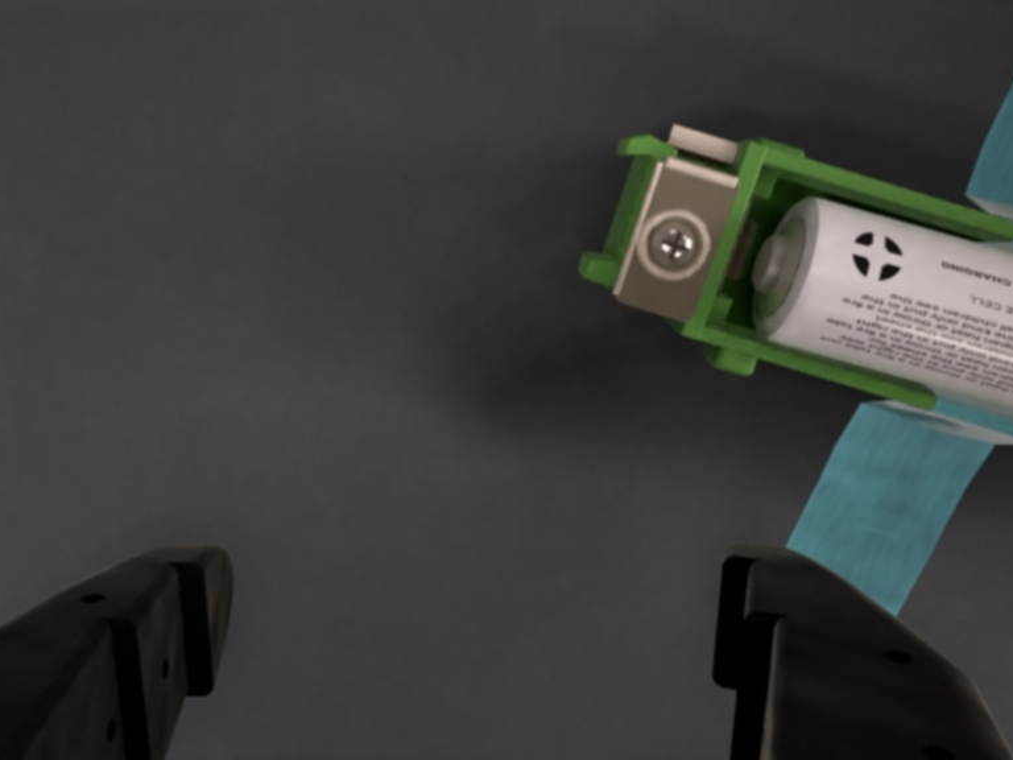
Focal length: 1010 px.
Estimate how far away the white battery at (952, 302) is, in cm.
9.6
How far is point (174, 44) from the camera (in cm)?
10.8
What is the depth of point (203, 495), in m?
0.119
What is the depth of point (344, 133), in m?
0.109
